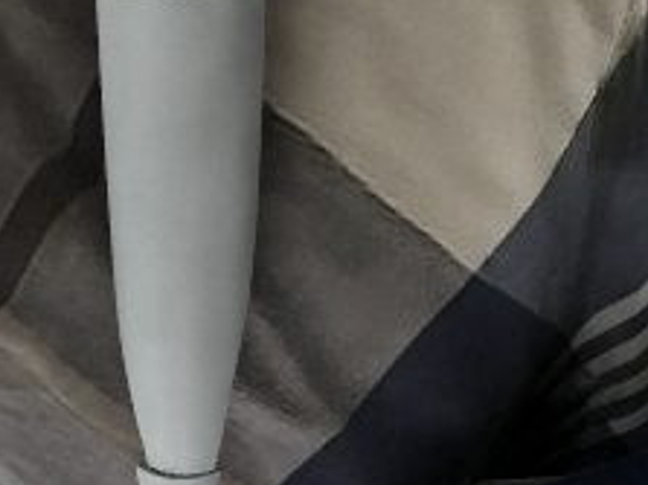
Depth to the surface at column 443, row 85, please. Roughly 0.133 metres
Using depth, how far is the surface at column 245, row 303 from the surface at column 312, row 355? Roughly 0.018 metres
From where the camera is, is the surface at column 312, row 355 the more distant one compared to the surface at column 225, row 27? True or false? True
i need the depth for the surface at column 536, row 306 Roughly 0.164 metres
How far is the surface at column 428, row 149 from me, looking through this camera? Roughly 0.136 metres
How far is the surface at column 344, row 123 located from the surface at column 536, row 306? Roughly 0.065 metres
